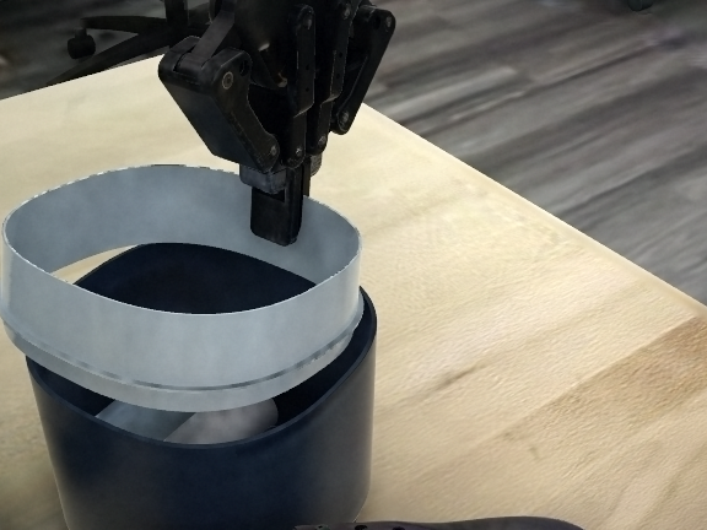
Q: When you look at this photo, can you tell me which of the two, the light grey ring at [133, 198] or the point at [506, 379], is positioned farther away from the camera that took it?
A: The point at [506, 379]
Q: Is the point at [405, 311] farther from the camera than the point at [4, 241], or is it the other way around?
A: The point at [405, 311]
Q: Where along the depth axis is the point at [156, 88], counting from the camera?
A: 857 millimeters
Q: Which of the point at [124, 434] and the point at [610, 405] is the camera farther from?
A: The point at [610, 405]
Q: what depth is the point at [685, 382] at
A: 577 millimeters
